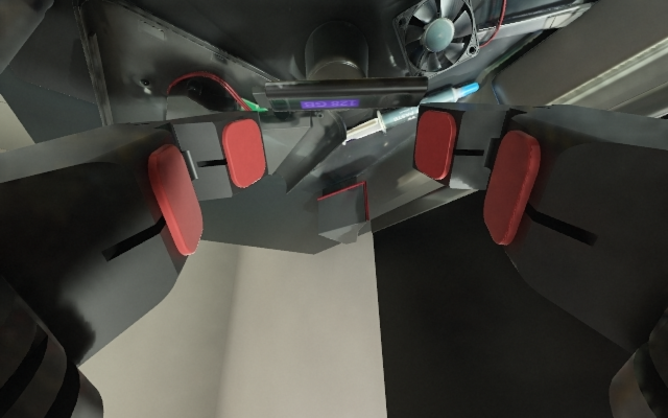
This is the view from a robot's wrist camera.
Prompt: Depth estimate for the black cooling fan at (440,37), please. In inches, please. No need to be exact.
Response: Its depth is about 7 in.

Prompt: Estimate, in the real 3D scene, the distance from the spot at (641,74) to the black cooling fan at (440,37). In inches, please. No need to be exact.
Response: Approximately 5 in.

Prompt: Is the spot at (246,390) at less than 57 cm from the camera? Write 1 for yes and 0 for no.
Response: 0

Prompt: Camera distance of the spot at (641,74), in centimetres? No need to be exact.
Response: I'd say 16 cm.

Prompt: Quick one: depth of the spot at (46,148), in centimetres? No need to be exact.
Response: The depth is 6 cm.

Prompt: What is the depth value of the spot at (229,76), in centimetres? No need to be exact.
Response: I'd estimate 22 cm.

